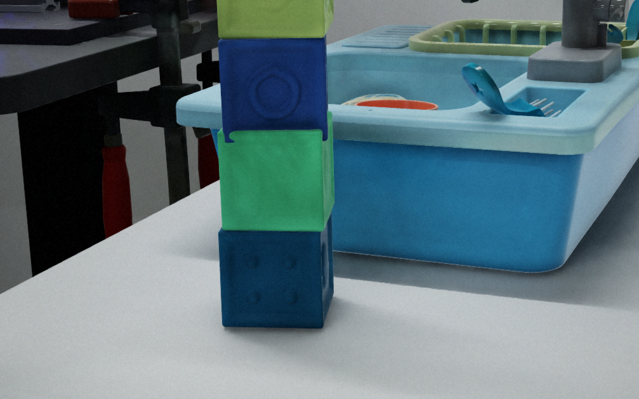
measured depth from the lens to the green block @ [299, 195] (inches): 23.3
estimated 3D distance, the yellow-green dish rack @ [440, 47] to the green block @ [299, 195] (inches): 13.0
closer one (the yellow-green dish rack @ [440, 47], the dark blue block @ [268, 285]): dark blue block
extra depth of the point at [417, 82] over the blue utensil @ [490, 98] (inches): 9.4
